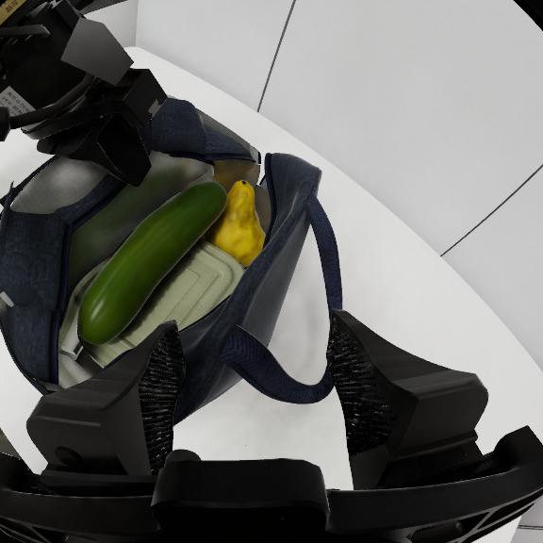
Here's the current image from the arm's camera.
Q: Could you tell me the side and height adjustment to line the gripper up with the surface at (x=92, y=248), in cm? Answer in a sentence.
A: Lining the jaws up with the surface at (x=92, y=248) requires a translation of 12.1cm left and 1.0cm up.
Q: The green cucumber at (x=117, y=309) — how far ahead of the fingertips along the approach axis, in cm? Answer in a sentence.
A: Moving straight along its axis, the tool tip reaches the level of the green cucumber after 6.4cm.
Q: Needed: the hand-frame displacement taking the fingertips to the surface at (x=536, y=186). [cm] Answer in a sentence.
A: The end effector reaches the surface at (x=536, y=186) with its fingertips after moving 36.3cm right, 7.2cm up and 18.5cm forward.
Q: What lateral offset separates the green cucumber from the gripper's fingertips, in cm? Answer in a sentence.
A: Compared with the fingertips, the green cucumber sits off to the side by 9.1cm left.
Q: how far do I still have to push forward to be even with the surface at (x=92, y=248)
[cm] Answer in a sentence.
A: The forward offset of the surface at (x=92, y=248) from the gripper's fingertips along the gripper's axis is 9.7cm.
Q: lateral delta fingertips to the surface at (x=86, y=310)
[cm] Answer in a sentence.
A: Relative to the jaws, the side-to-side position of the surface at (x=86, y=310) is 11.2cm left.
